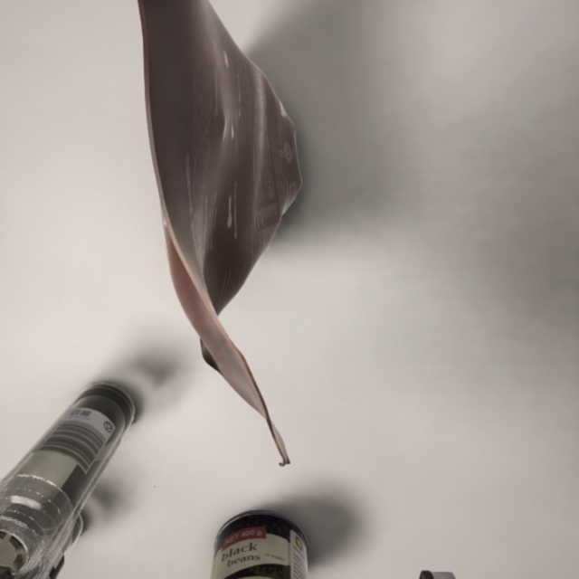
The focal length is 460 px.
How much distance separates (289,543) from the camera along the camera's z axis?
0.335 meters

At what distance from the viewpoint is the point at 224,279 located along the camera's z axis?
7.68 inches

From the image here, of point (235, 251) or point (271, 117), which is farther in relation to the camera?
point (271, 117)

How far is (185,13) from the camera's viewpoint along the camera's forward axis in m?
0.104

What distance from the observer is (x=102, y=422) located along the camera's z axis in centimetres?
28.5

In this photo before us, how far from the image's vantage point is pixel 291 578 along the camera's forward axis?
308mm

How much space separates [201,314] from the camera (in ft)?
0.515

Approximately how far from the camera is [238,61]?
17.2 cm

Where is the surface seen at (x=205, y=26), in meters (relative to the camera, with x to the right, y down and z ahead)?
(-0.023, -0.072, 0.124)

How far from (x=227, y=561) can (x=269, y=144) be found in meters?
0.279

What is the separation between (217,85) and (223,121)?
1.0cm

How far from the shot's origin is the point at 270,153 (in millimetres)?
235

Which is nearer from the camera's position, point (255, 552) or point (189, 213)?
point (189, 213)

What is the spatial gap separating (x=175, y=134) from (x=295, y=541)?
0.328 meters

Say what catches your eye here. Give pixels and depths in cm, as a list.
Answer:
- brown pouch (202, 135): 12.5 cm

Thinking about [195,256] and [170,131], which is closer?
[170,131]

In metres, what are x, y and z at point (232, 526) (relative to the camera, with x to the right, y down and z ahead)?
(-0.044, 0.182, 0.349)
